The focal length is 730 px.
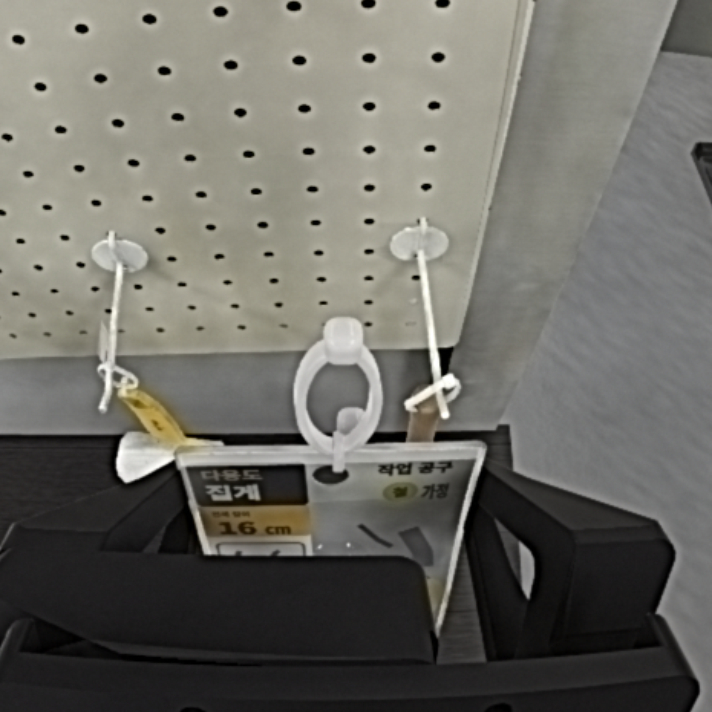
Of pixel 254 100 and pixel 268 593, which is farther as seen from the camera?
pixel 254 100

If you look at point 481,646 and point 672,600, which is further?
point 672,600

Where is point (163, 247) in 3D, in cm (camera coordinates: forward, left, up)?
(40.8, 11.1, 6.3)

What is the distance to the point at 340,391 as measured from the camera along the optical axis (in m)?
0.680

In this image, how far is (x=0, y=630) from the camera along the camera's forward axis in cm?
10.1

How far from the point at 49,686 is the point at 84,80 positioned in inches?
10.85

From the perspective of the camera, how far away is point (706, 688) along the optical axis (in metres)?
1.404

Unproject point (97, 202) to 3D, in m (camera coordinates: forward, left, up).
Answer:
(0.418, 0.156, 0.094)

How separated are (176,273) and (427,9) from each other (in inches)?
9.16

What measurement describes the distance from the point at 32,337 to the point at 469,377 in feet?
1.231

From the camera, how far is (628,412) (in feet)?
5.596

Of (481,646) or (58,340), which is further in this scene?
(481,646)

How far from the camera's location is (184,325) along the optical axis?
49.2 cm

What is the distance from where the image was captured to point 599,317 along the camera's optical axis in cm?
182.3

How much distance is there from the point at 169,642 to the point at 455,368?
55.6 cm

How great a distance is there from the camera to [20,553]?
10.5 cm

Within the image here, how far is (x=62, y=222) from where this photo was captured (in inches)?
14.97
